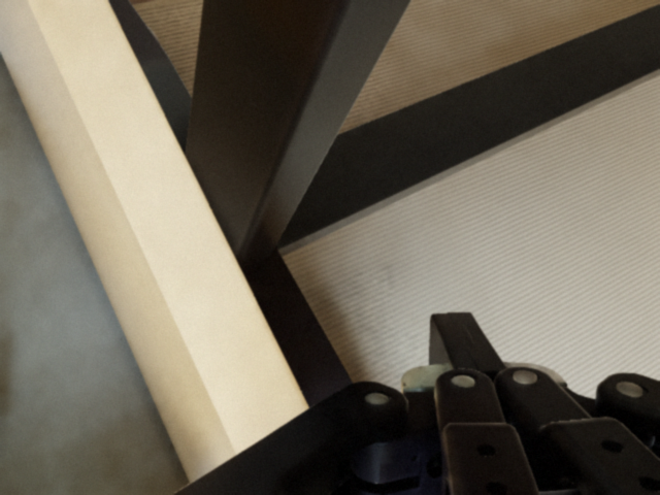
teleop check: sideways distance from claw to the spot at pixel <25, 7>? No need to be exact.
14 centimeters to the left.
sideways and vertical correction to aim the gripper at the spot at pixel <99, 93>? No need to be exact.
10 centimeters to the left; 7 centimeters up.
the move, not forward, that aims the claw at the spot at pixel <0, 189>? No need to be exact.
22 centimeters to the left; 1 centimeter up.
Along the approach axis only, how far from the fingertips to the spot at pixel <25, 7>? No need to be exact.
Roughly 7 centimeters.
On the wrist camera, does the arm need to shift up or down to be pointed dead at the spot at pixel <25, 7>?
Up.
